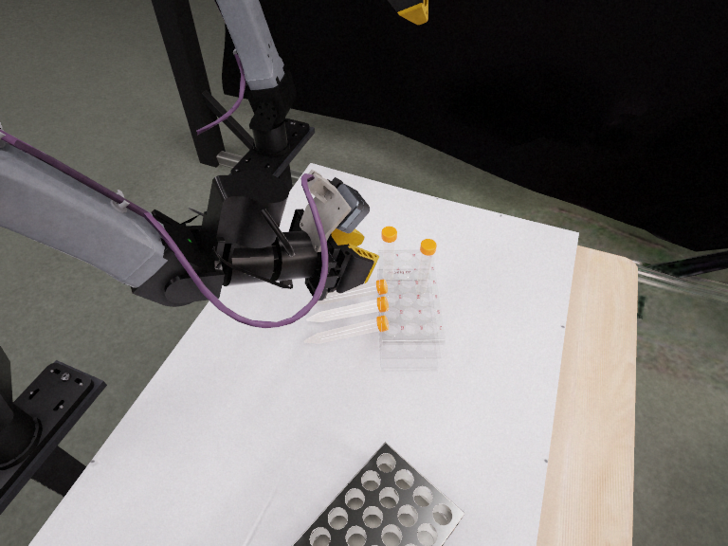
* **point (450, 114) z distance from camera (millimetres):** 1612
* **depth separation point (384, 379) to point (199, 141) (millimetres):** 1243
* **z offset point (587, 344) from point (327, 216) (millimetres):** 154
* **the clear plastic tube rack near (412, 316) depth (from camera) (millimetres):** 683
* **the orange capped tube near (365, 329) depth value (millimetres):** 627
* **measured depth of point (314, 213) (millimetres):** 466
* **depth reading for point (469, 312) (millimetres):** 693
